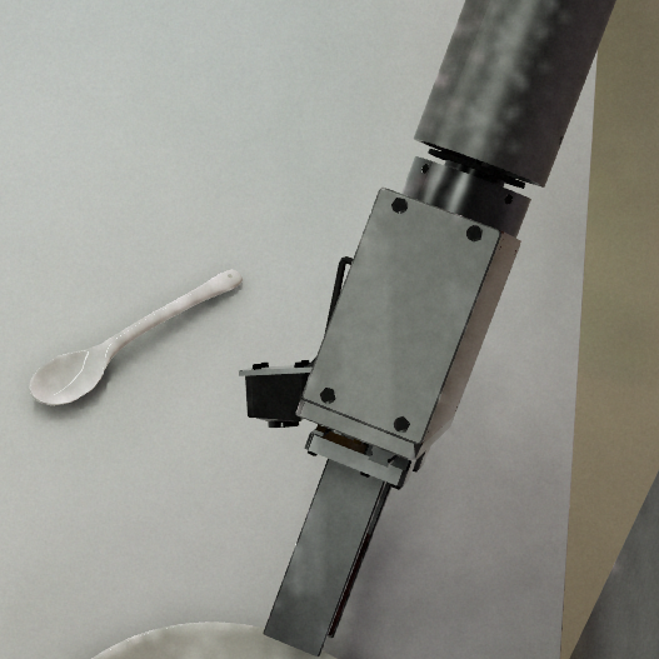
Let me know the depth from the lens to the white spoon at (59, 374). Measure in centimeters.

80.3 cm

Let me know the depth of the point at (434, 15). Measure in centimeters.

103.1 cm

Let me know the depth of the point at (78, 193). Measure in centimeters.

88.8 cm

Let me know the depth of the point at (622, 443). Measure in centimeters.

182.1 cm

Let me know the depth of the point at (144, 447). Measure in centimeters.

78.9 cm

